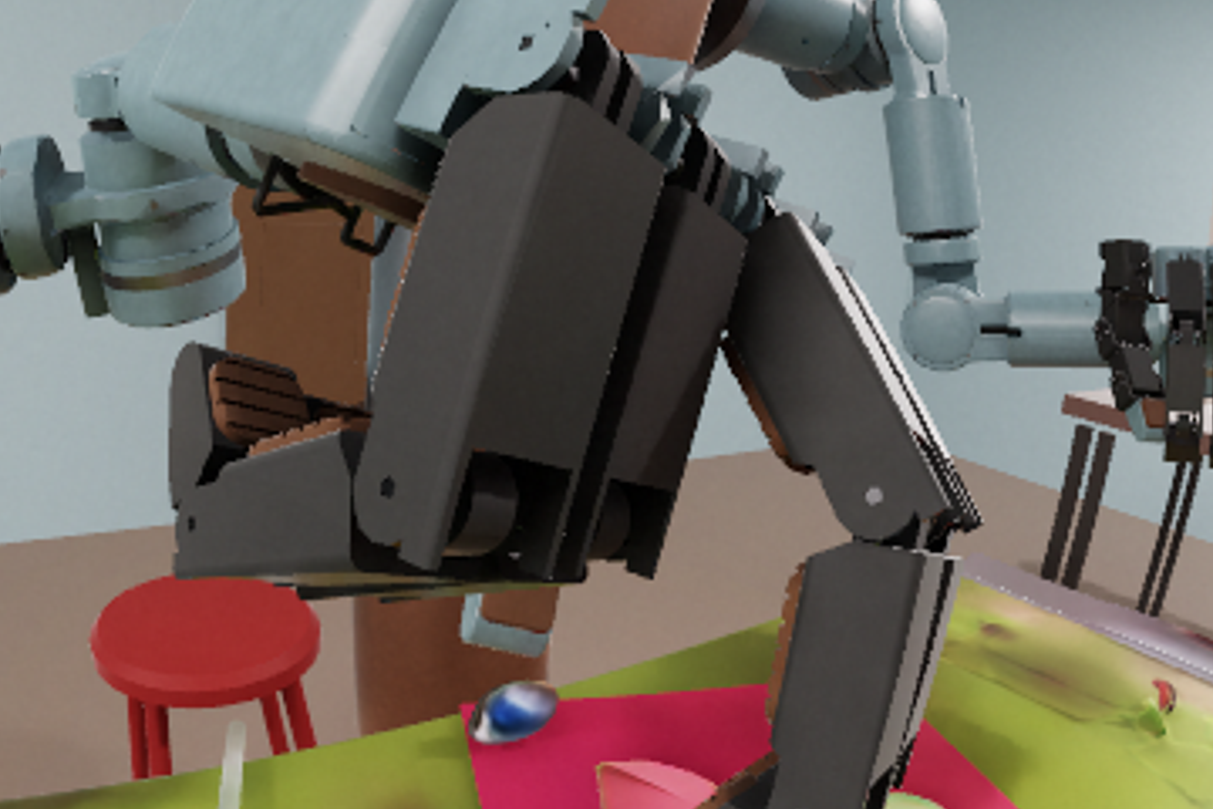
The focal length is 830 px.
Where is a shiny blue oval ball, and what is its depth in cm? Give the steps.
Location: (493, 723)
Opposite edges: (471, 712), (555, 712)
Size in the image = 555 - 471 = 84 px
Real size ≈ 3.4 cm
Depth = focal length * real size / size in the image = 830 * 3.4 / 84 = 33.6 cm
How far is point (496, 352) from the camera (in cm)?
8.2
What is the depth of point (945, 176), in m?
0.671
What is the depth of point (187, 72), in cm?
12.3
